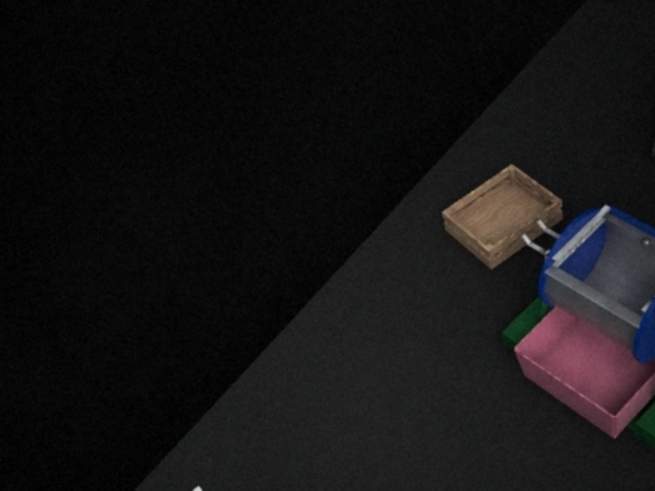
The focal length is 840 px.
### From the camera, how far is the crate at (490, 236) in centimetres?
I'd estimate 103.1 centimeters.

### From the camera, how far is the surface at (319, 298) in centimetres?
I'd estimate 104.1 centimeters.

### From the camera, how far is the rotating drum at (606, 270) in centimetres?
I'd estimate 86.5 centimeters.

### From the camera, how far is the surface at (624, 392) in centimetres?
I'd estimate 86.0 centimeters.

